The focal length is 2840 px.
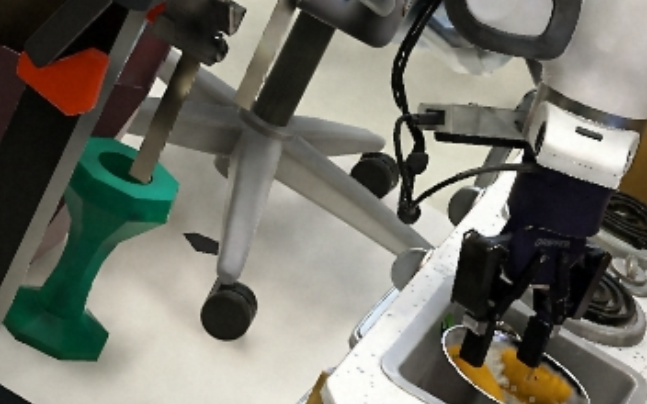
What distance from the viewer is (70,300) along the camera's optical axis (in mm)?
3112

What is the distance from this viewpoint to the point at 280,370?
3312 millimetres

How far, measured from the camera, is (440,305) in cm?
220.9

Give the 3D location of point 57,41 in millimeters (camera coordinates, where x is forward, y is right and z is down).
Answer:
(2312, -215, -130)

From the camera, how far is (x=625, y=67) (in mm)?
2086

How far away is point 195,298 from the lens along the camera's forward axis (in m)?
3.38

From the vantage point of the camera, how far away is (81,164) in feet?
9.95

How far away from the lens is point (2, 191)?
248.2 centimetres

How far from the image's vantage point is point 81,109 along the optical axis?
232.4 cm

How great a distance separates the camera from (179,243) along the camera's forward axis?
11.446ft
